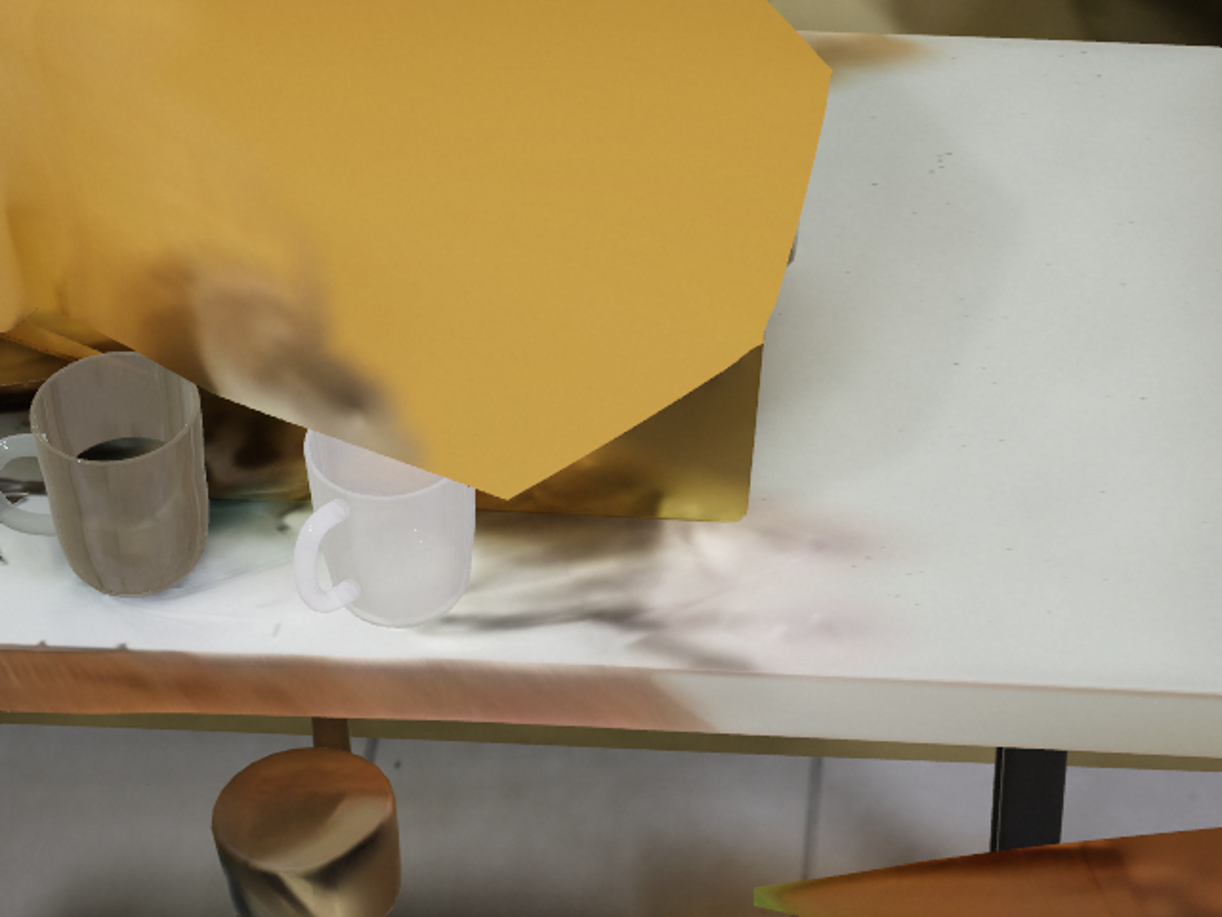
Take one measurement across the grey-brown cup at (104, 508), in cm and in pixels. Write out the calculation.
Real size ≈ 10.7 cm
Opposite edges: (104, 353), (104, 594)
Apparent size = 594 − 353 = 241 px
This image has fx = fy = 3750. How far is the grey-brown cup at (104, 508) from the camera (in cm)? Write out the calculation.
Depth = focal length × real size ÷ apparent size = 3750 × 10.7 ÷ 241 = 166.5 cm
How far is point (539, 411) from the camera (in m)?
1.600
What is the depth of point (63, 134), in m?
1.619
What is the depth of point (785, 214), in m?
1.629
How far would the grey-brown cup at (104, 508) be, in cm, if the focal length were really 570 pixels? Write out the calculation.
Depth = focal length × real size ÷ apparent size = 570 × 10.7 ÷ 241 = 25.3 cm
